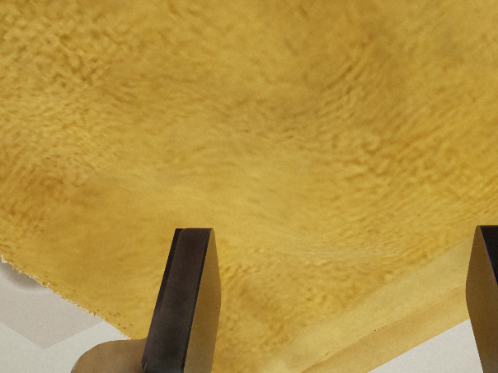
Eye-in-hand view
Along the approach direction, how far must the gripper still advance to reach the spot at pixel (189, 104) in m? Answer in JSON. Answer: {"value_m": 0.018}
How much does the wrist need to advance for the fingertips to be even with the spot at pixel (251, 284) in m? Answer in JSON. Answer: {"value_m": 0.033}
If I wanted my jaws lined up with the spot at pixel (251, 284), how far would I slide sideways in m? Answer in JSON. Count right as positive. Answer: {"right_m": -0.025}
